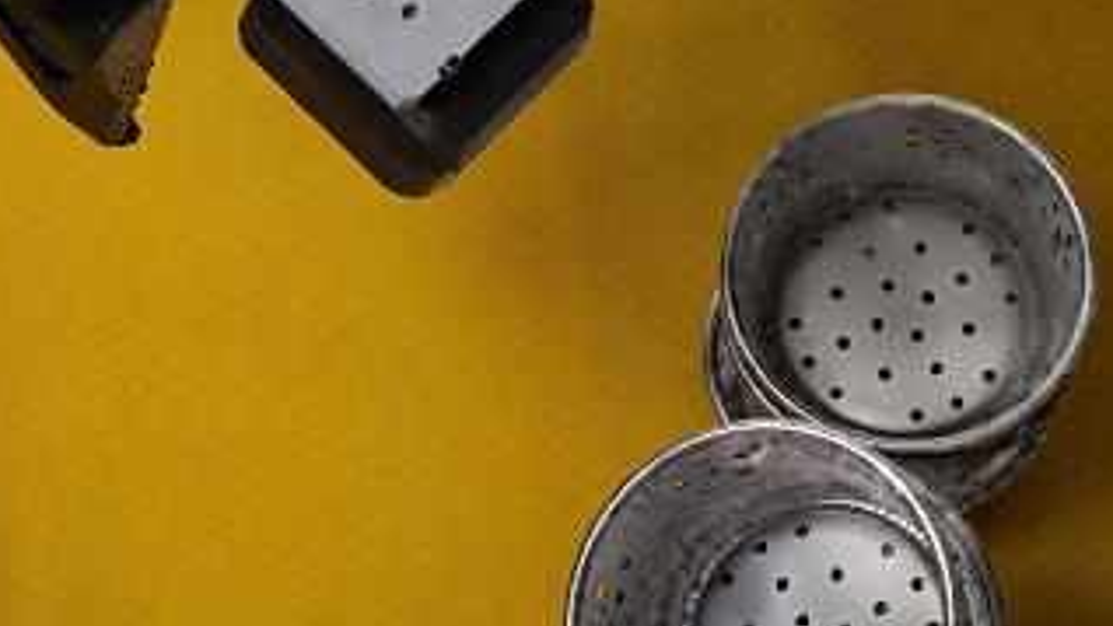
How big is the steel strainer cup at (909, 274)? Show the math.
Actual size ≈ 7.5 cm
Endpoints: (721, 274), (1099, 274)
Size in the image = 1099 − 721 = 378 px
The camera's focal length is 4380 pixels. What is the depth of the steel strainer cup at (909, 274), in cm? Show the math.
Depth = focal length × actual size ÷ size in the image = 4380 × 7.5 ÷ 378 = 86.9 cm
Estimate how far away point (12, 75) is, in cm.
99.4
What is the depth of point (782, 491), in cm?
82.0
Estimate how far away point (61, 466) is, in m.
0.95
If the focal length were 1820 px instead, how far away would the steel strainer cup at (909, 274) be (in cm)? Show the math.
Depth = focal length × actual size ÷ size in the image = 1820 × 7.5 ÷ 378 = 36.1 cm
